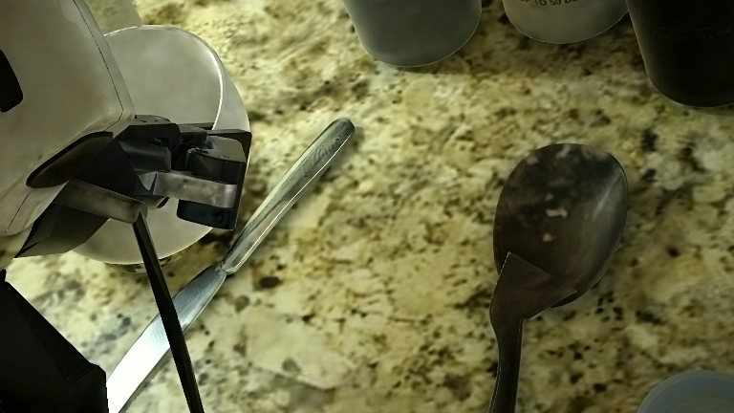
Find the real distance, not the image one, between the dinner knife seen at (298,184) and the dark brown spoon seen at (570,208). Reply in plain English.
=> The Euclidean distance from the dinner knife seen at (298,184) to the dark brown spoon seen at (570,208) measures 0.15 metres.
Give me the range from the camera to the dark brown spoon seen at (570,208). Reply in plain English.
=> The image puts the dark brown spoon seen at (570,208) at a depth of 1.21 metres.
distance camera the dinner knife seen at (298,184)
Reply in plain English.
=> The distance from the camera to the dinner knife seen at (298,184) is 1.27 metres.
